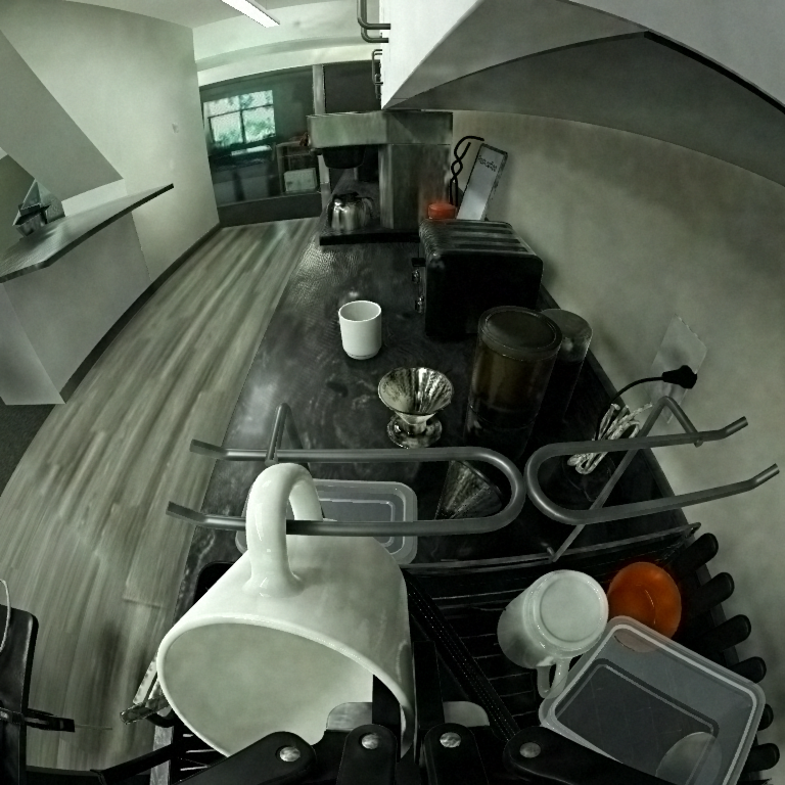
### In order to align with the white mug at (546, 628), should the arm translate left or right?
Hmm, right.

### Gripper needs to face the brown cylindrical container at (514, 336). What's the shift across and up/down?
0.137 m right and 0.135 m up should do it.

### I need the approach-axis distance from the fingertips to the black dish rack at (497, 580).
Roughly 0.175 m.

### Should the hand be moved left or right to match up with the black dish rack at (497, 580)?
Right, as far as I can tell.

### What depth does the camera see the brown cylindrical container at (514, 336) at?
0.428 m from the camera.

### How far must the end effector move forward until its tips are level with the white mug at (546, 628)?
I'd say 0.118 m.

